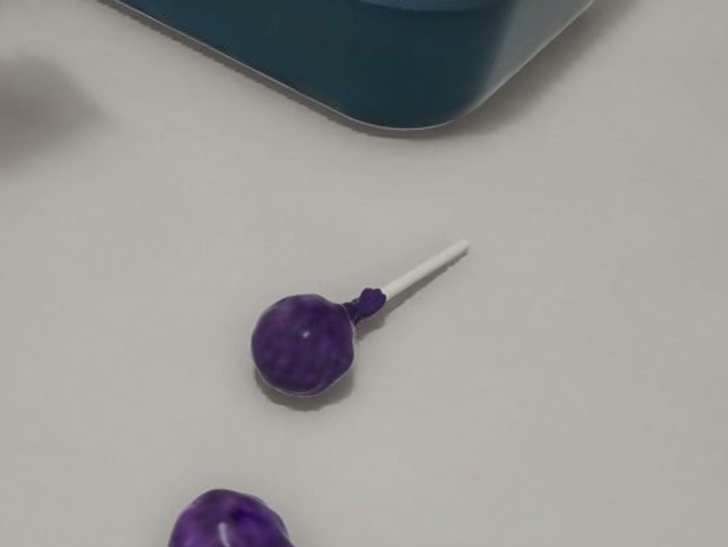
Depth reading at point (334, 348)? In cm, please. 28.7 cm
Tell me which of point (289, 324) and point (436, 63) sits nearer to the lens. Point (289, 324)
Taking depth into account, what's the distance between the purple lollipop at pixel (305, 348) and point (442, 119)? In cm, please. 12.1 cm
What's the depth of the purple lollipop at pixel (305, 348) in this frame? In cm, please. 28.3 cm
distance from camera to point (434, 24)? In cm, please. 33.8 cm
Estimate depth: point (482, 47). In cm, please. 35.4 cm
